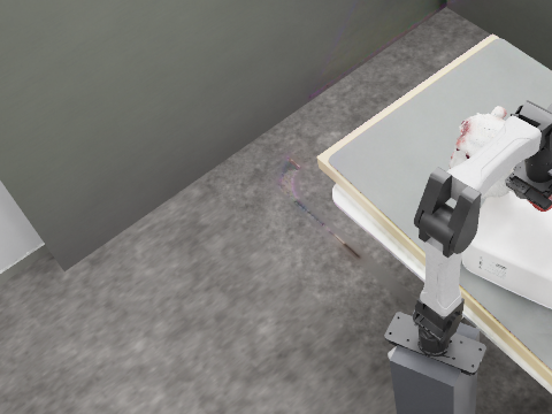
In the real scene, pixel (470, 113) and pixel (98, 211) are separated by 1.41 metres, point to point.
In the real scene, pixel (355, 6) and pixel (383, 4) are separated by 0.15 metres, point to point.
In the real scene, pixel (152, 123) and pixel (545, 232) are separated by 1.51 metres, point to point.
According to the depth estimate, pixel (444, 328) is 1.56 metres from the camera.
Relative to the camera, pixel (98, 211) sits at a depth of 2.86 metres.
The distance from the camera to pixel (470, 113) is 2.04 metres.
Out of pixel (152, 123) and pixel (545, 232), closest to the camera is pixel (545, 232).
